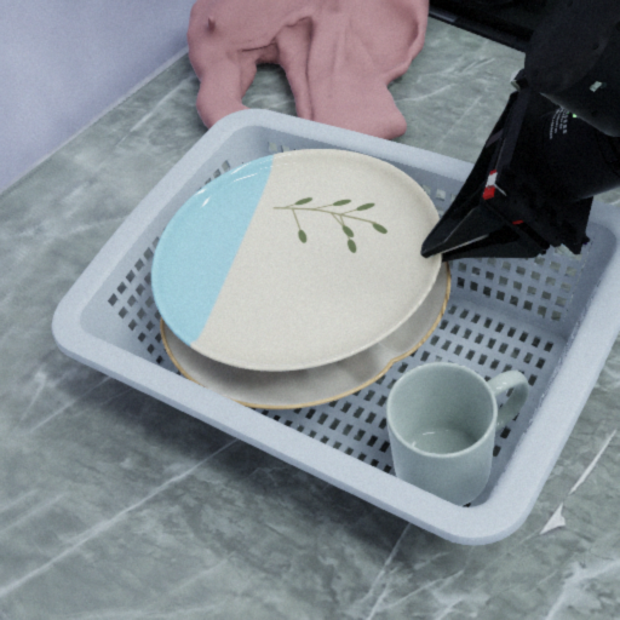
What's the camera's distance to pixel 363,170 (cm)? 67.8
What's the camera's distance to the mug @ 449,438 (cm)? 64.6
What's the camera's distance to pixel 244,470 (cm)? 66.4
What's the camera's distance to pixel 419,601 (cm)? 58.8
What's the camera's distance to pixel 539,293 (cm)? 68.0
